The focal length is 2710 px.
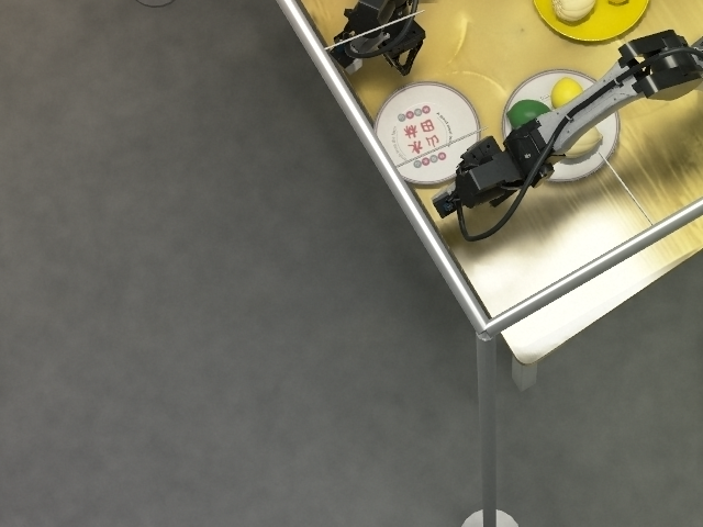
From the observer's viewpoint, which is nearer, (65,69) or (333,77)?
(333,77)

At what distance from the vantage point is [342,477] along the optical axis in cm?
513.8

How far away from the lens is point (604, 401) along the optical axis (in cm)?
514.5

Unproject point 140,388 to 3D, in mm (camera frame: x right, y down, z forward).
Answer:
(-406, 239, 5198)

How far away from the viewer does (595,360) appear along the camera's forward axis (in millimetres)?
5164

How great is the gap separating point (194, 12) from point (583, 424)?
1123 mm

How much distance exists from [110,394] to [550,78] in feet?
3.91

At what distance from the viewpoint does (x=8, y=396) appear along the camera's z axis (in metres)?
5.21

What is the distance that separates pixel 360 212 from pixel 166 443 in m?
0.58

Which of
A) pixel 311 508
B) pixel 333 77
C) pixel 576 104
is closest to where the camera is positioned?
pixel 333 77

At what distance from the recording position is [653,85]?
4071 millimetres

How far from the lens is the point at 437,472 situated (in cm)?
513.1

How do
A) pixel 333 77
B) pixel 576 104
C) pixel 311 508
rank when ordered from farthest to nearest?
pixel 311 508
pixel 576 104
pixel 333 77

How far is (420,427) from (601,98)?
47.54 inches

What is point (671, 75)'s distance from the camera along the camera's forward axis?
409.6cm

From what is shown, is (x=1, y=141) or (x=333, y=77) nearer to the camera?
(x=333, y=77)

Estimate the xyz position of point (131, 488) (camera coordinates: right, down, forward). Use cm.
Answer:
(-41.9, 42.8, 515.5)

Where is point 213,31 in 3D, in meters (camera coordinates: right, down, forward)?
(-0.273, -0.459, 5.355)

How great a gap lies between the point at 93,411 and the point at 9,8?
0.84 metres

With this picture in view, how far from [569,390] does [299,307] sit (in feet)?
1.78

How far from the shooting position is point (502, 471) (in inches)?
201.75

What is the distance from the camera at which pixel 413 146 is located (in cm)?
450.7
